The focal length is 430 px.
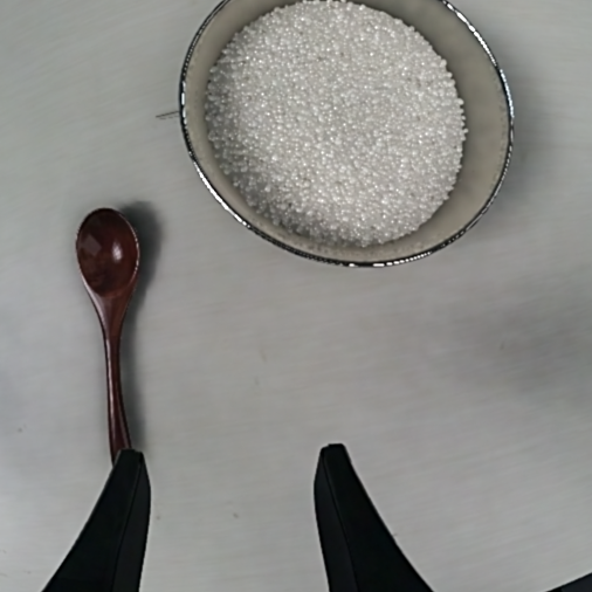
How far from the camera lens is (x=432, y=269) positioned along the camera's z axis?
0.778 ft

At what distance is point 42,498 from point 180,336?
0.16m

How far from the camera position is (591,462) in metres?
0.25

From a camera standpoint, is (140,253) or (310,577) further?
(310,577)

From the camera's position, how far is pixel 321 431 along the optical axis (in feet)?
0.80

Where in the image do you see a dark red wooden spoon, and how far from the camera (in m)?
(116, 235), 0.223 m

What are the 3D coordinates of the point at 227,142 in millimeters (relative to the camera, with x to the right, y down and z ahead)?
(-29, -69, 184)

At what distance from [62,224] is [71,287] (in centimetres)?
3.9

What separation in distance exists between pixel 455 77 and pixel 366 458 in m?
0.22

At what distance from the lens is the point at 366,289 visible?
23.7cm

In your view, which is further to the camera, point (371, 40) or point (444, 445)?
point (444, 445)

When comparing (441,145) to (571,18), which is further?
(571,18)

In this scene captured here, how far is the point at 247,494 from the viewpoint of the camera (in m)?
0.25

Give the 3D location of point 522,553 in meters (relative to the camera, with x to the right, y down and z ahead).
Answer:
(0.181, 0.185, 0.258)

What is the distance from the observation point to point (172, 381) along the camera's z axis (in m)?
0.24

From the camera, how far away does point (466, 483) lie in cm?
25.0

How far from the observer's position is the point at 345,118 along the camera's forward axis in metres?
0.19

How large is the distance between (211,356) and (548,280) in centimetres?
21.0
